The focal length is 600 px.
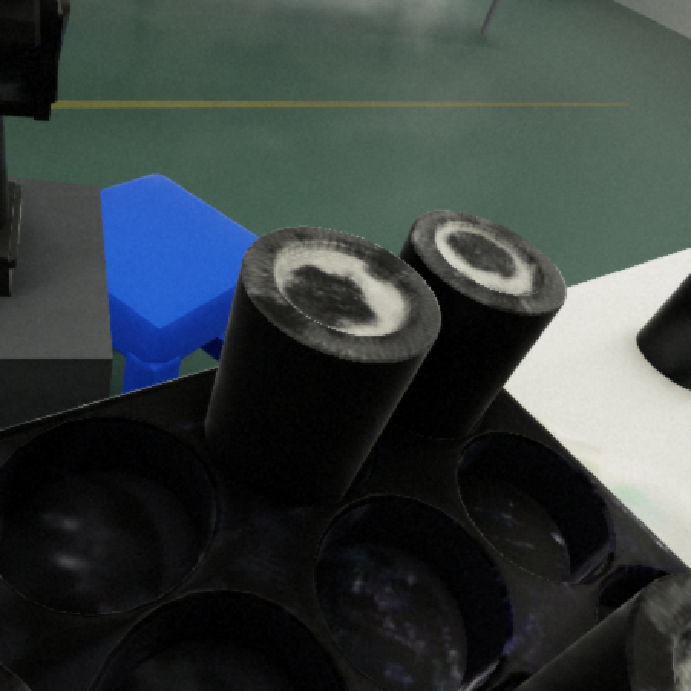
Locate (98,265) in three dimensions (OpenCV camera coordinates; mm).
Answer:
(-123, -40, 299)

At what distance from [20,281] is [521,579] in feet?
0.805

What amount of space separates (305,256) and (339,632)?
0.123 meters

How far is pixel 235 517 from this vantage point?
187 millimetres

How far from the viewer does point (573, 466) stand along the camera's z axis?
0.832ft

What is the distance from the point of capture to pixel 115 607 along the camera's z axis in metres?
0.182

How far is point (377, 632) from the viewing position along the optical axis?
203 mm

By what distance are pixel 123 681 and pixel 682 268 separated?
0.535 m

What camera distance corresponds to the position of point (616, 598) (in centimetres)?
23.7

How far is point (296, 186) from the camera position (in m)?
1.965

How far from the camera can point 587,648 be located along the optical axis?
0.134m

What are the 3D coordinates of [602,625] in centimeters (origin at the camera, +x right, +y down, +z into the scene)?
(5.7, 6.2, 13.5)

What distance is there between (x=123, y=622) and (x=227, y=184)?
179.7 centimetres

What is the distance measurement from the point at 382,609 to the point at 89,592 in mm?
96

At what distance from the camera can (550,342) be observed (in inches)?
14.81

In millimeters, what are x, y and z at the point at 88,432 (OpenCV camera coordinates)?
(-85, 29, 199)

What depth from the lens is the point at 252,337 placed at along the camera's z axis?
165 mm
